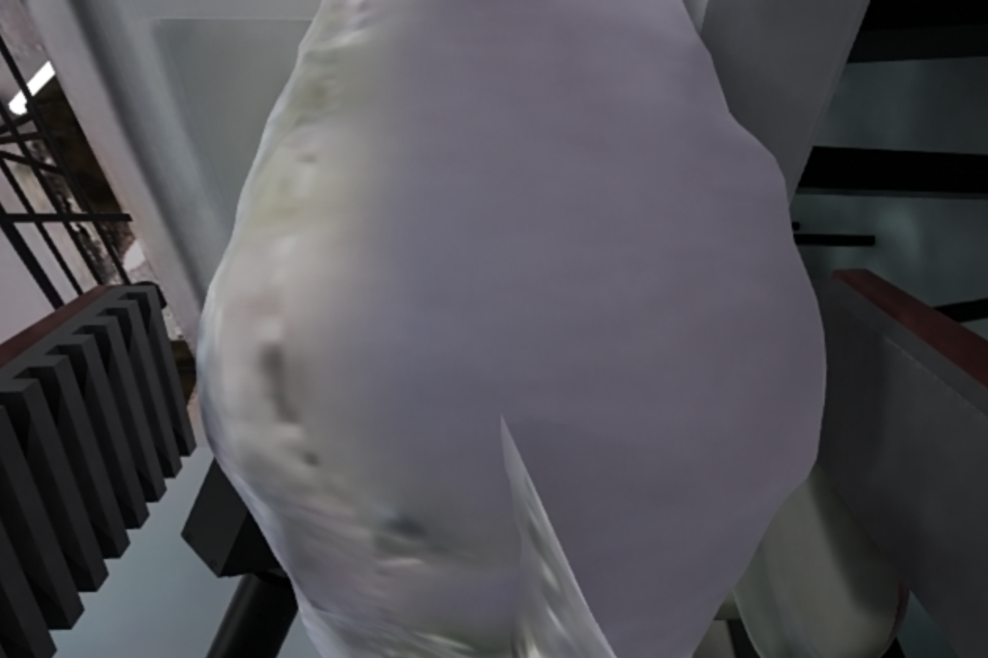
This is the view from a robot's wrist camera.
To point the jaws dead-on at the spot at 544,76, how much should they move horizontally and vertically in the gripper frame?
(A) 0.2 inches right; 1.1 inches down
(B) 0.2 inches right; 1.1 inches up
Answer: (B)
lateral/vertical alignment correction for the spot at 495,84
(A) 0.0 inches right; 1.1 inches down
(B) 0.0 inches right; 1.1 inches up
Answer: (B)
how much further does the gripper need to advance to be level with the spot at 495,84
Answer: 0.3 inches
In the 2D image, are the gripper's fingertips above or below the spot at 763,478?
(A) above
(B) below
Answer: (A)
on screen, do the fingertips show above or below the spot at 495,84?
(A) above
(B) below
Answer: (B)
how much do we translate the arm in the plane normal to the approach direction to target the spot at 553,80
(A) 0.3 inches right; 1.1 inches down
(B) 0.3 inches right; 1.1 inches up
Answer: (B)
